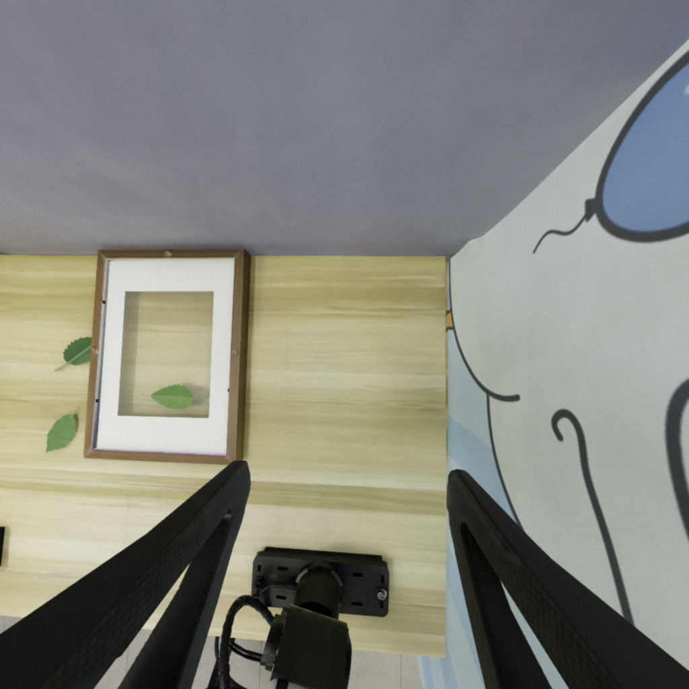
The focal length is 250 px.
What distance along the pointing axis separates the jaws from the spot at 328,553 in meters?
0.140 m
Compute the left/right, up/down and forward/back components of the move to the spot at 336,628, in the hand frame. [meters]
left by 0.011 m, then down by 0.301 m, then forward by 0.043 m
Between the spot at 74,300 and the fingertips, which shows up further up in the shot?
the spot at 74,300
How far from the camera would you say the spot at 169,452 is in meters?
0.383 m
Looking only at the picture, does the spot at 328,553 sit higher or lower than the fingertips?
lower
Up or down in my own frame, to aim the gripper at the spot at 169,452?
down
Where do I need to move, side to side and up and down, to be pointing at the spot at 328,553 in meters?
left by 0.033 m, then down by 0.370 m
